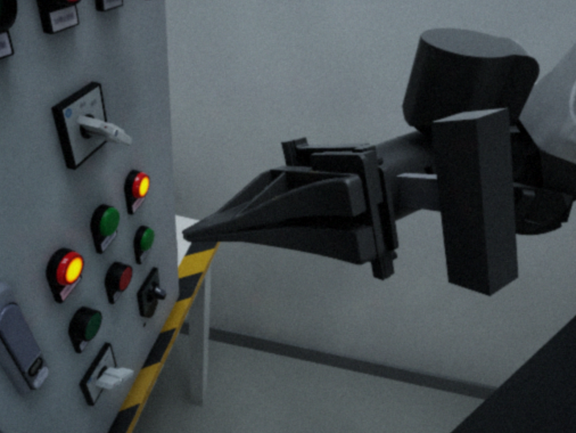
**Which object lies further away from the lens, pixel (74,289) or pixel (334,385)?**
pixel (334,385)

**Which object lies further away from the lens, pixel (438,329) or pixel (572,40)?**
pixel (438,329)

**Which object lies further away from the lens, pixel (306,318) or pixel (43,226)?**
pixel (306,318)

**Depth estimate for pixel (274,320), please.**
4.4 ft

**Give the 3D distance separating pixel (572,40) and pixel (438,329).**
2.9 ft

